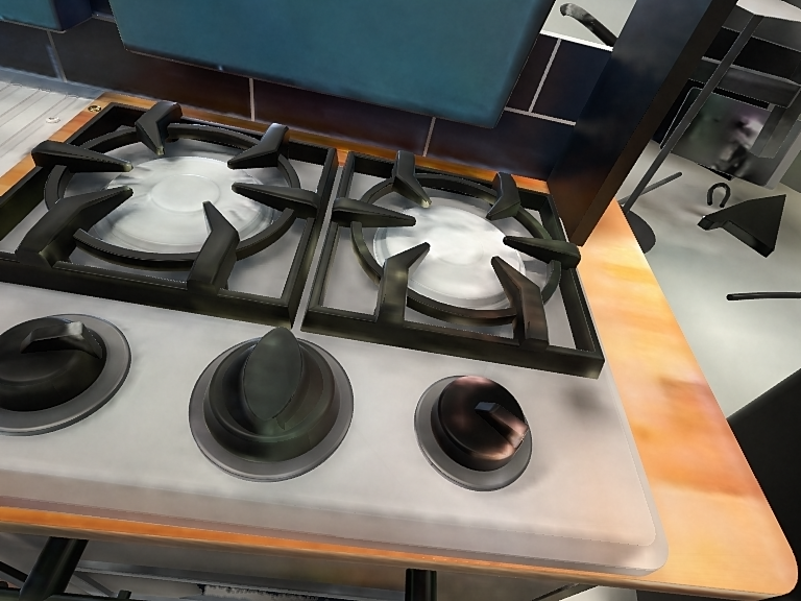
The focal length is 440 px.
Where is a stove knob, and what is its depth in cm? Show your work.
Location: (56, 349)
Edge pixels: (53, 317), (53, 406)
Span in the image = 406 - 317 = 89 px
Physical span: about 3.2 cm
Depth = focal length * physical span / span in the image = 440 * 3.2 / 89 = 15.8 cm
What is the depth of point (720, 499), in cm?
19.3
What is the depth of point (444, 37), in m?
0.25
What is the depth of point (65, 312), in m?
0.18
